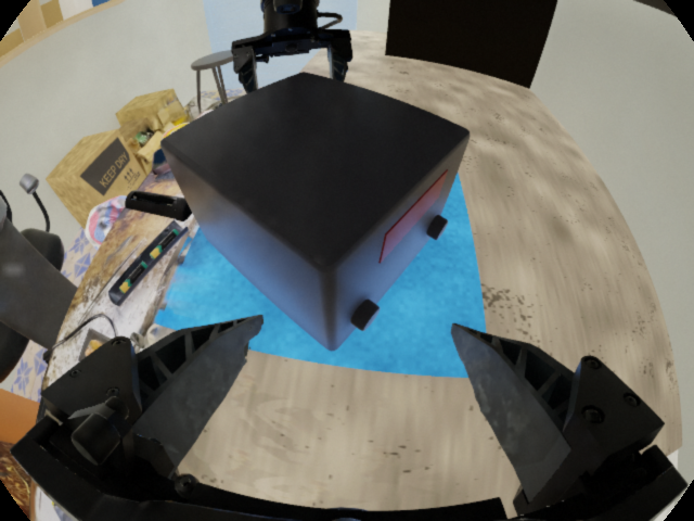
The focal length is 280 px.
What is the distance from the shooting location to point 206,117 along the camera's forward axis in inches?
7.62

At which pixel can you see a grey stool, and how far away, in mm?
(200, 66), 1238 mm

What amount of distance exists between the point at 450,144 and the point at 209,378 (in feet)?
0.623

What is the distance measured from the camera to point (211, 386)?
0.075 metres

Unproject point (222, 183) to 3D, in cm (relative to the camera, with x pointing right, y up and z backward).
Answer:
(-7.0, 4.3, -14.5)

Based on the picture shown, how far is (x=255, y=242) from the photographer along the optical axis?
6.18 inches

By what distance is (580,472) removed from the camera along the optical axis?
0.030 m

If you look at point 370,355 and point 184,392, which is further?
point 370,355

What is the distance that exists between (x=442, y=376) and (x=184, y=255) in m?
0.286

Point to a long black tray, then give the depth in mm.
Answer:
(115,294), 247 mm

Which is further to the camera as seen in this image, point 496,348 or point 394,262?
point 394,262

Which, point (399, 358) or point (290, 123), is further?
point (399, 358)

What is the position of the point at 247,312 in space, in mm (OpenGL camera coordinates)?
(-91, -47, -244)

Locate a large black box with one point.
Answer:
(356, 202)

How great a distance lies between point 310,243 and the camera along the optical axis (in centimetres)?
12.3

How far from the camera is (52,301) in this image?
0.257 meters

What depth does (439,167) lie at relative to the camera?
16.6cm

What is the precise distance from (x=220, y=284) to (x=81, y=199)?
155.6cm

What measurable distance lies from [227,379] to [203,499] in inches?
2.54

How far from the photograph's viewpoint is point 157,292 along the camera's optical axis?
9.91 inches
